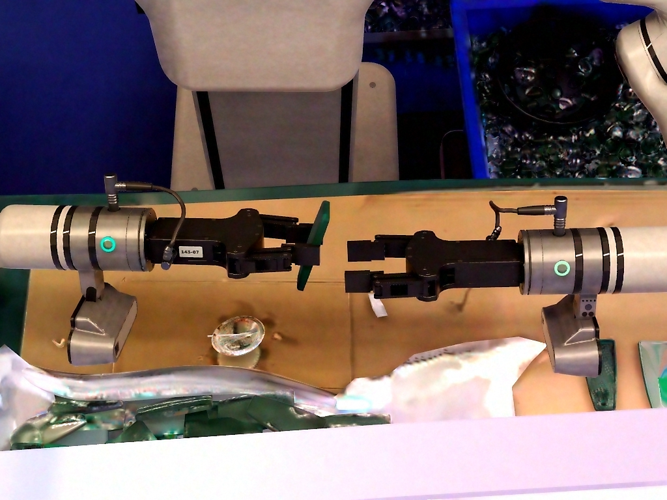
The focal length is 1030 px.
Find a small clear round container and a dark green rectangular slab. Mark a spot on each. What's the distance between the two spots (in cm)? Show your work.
Small clear round container: at (245, 338), depth ≈ 111.1 cm
Dark green rectangular slab: at (315, 233), depth ≈ 87.7 cm
Gap in the image plane ≈ 13.6 cm
Depth gap = 111.1 - 87.7 = 23.4 cm
Distance = √(gap in the image plane² + depth gap²) = √(13.6² + 23.4²) = 27.1 cm
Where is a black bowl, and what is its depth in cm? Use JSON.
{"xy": [532, 36], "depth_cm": 160.0}
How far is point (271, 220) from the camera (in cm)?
92.5
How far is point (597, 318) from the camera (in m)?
1.135
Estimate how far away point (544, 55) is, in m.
1.615
